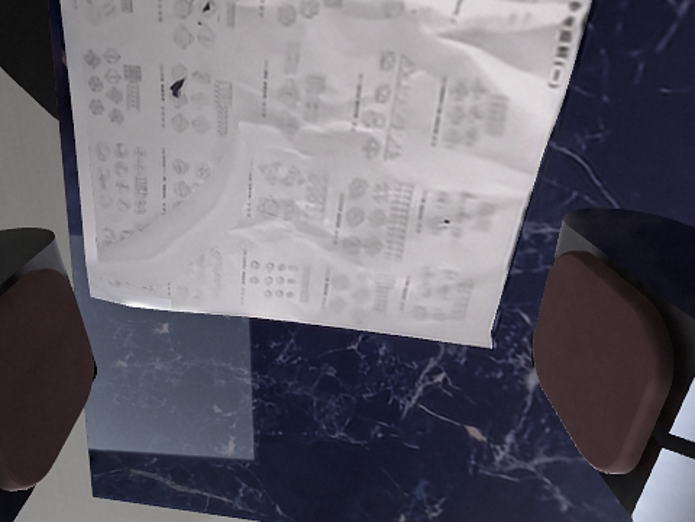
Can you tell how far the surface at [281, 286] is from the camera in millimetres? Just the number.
292
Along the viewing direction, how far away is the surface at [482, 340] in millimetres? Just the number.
304
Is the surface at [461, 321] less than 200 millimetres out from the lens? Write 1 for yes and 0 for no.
0
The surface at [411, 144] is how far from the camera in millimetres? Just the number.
263
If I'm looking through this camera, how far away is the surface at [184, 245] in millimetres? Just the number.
281
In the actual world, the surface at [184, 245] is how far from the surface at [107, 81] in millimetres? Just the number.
110
